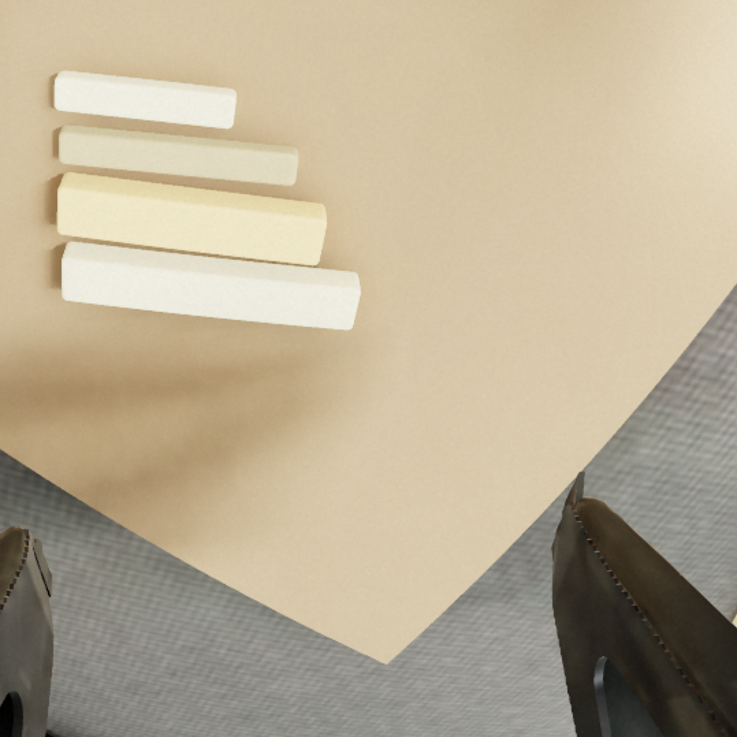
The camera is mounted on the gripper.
Query: Depth order question: does the surface at (241, 490) come after the surface at (136, 360) going away from the camera? True or false?
Result: true
Query: Tell me the distance from the viewpoint to the white nut near (259, 294). [inches]
Result: about 4.9 in
Query: What's the range from the camera to the surface at (297, 350)? [inches]
Result: about 5.5 in
Query: Which one is farther, camera-wise: the surface at (708, 230) or the surface at (224, 477)?
Result: the surface at (224, 477)
Query: Please estimate how far the white nut near (259, 294) lies from the surface at (488, 315). [inches]
Result: about 1.5 in
Query: How far from the camera would you say the surface at (209, 233) is? [inches]
Result: about 4.5 in
Query: Find the depth of the surface at (488, 315). [inches]
Result: about 5.4 in
